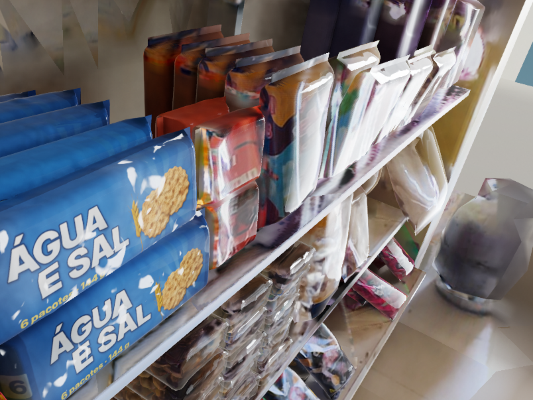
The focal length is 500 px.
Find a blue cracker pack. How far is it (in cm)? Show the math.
Pixel: (63, 253)
Endpoints: (40, 185), (83, 291)
Size in pixels = sqrt((83 - 40)**2 + (291 - 185)**2) = 114 px
Physical size ~ 8.4 cm
Distance from the camera = focal length * physical size / size in pixels = 500 * 8.4 / 114 = 36.8 cm
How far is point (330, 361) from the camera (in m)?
1.316
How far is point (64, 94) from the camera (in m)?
0.500
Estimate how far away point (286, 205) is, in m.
0.628
